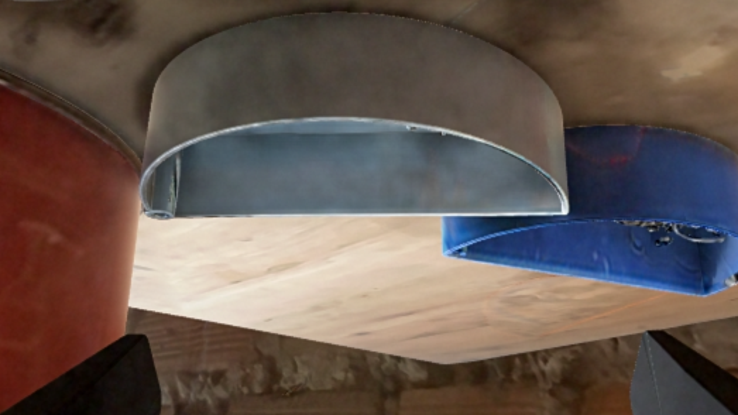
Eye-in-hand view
How far ahead of the fingertips is the pale grey half round tray near 304,110, measured along the gripper's pointing direction (centimeters)? Format: JSON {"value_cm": 3.8}
Is the gripper pointing at the pale grey half round tray near 304,110 tightly enough, meaning within 2 cm? Format: JSON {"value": false}
Report the depth value at pixel 512,19. Use centimeters. Format: JSON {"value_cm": 14.5}
which way to nudge the arm for pixel 512,19, left or right
Format: JSON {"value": "right"}
is pixel 295,14 left of the jaws
Format: JSON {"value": true}
